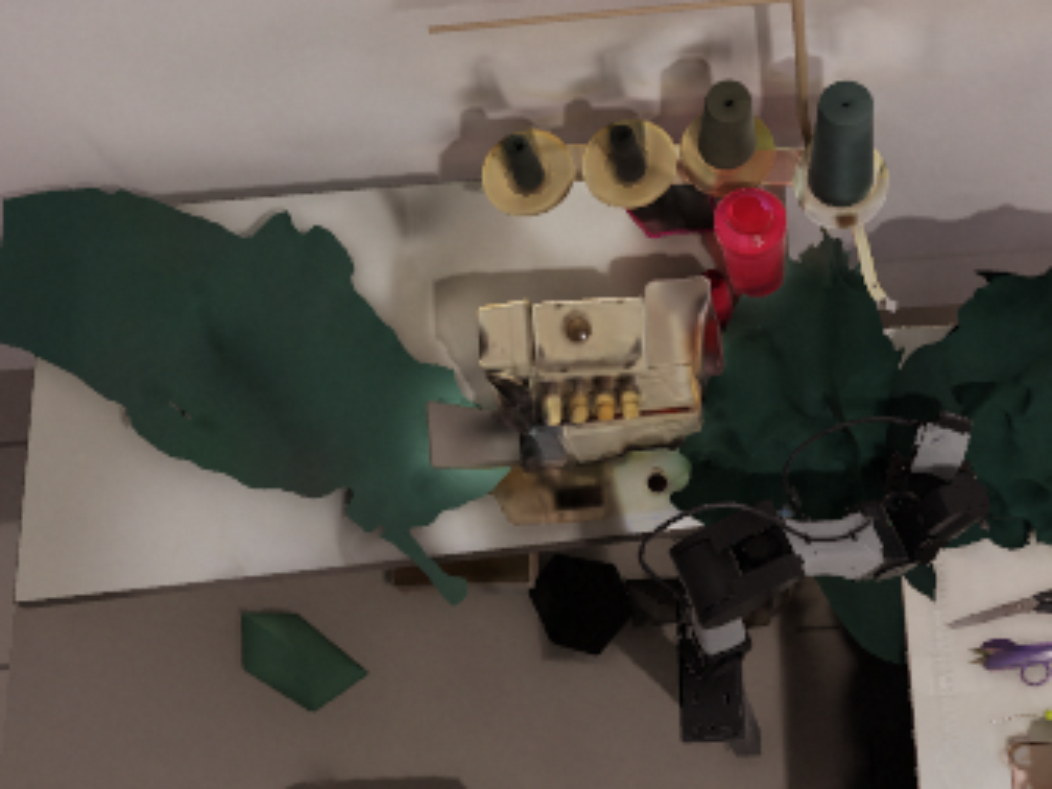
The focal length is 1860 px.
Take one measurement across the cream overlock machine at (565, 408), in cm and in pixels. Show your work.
Actual size ≈ 38.0 cm
Edge pixels: (429, 430), (704, 387)
Size in pixels = √((704 − 429)² + (430 − 387)²) = 278 px
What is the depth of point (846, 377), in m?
2.36
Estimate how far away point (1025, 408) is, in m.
2.31
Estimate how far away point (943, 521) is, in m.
2.11
